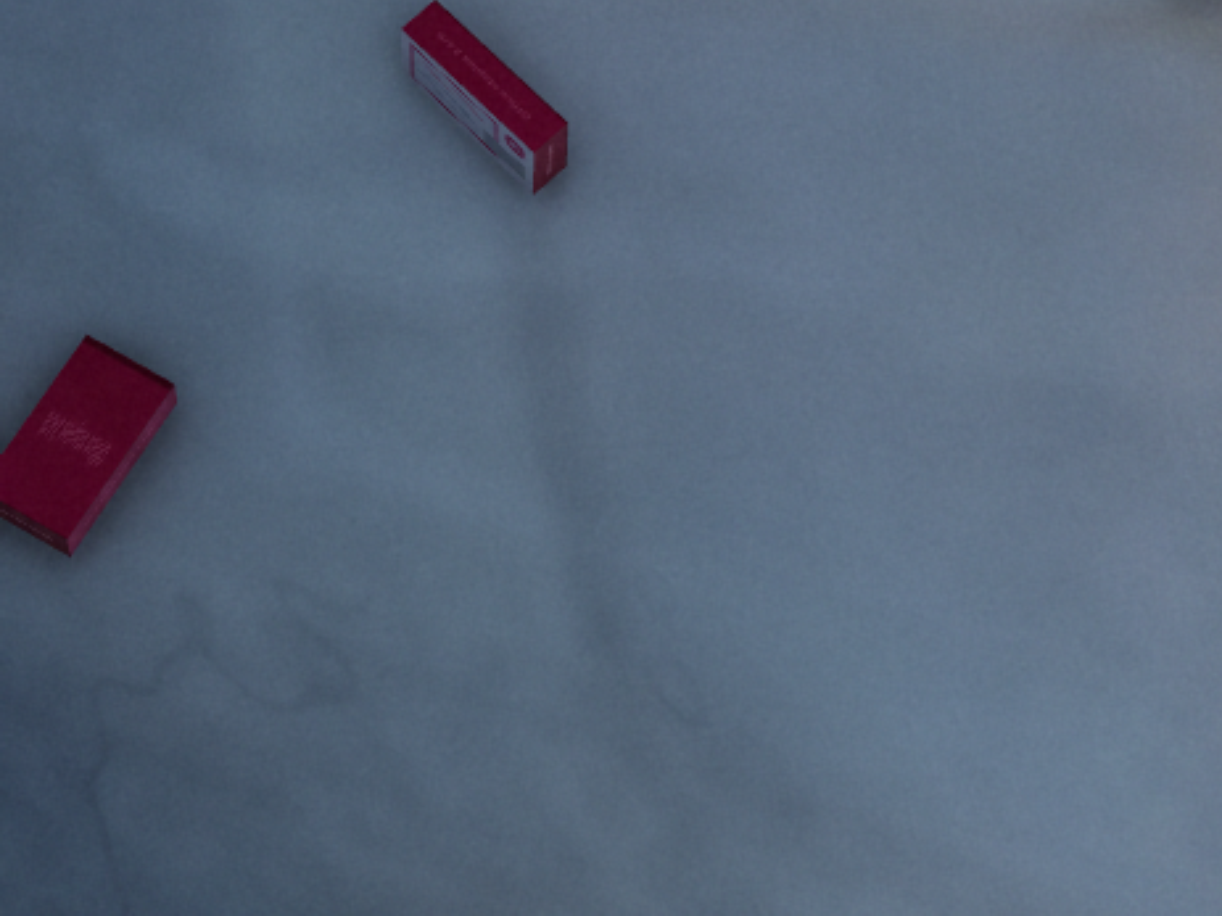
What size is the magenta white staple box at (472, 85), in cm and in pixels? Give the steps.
Actual span ≈ 7.5 cm
Edge pixels: (406, 24), (562, 170)
Span in the image = sqrt((562 - 406)^2 + (170 - 24)^2) = 214 px
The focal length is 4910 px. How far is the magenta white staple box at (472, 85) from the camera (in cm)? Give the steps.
Depth = focal length * actual span / span in the image = 4910 * 7.5 / 214 = 172.1 cm
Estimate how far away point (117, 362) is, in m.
1.673
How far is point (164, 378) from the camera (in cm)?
167.2
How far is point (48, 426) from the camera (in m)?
1.662
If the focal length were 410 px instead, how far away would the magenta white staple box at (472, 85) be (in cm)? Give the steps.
Depth = focal length * actual span / span in the image = 410 * 7.5 / 214 = 14.4 cm
